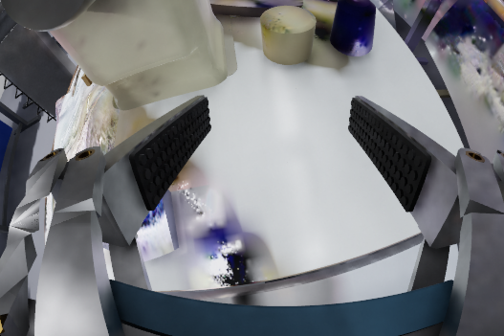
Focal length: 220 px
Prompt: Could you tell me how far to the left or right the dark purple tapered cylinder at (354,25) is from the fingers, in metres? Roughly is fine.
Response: right by 0.08 m

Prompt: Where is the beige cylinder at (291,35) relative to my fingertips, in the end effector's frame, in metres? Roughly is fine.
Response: right by 0.01 m, up by 0.05 m, forward by 0.10 m

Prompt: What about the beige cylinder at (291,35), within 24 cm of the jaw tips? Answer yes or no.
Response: yes

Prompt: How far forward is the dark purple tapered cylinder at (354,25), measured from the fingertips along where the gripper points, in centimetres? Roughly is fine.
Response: 12 cm

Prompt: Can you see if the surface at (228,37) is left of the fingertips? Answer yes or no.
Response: yes

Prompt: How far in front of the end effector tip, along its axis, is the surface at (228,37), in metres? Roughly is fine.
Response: 0.18 m

